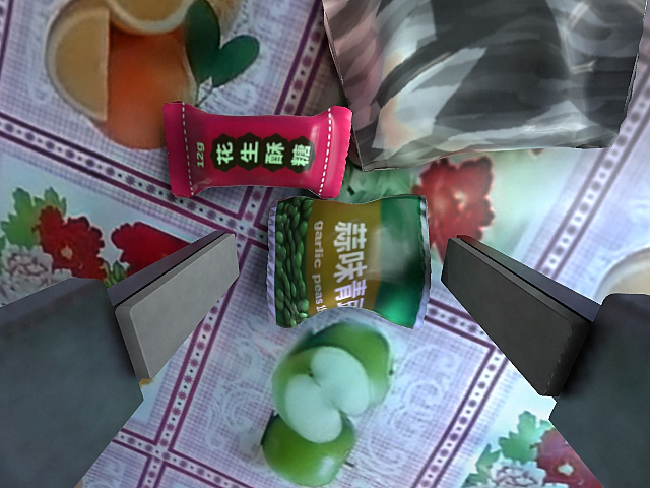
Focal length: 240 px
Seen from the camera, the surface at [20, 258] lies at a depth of 0.11m.
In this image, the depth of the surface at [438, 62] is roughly 0.07m.
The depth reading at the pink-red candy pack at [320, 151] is 0.08m.
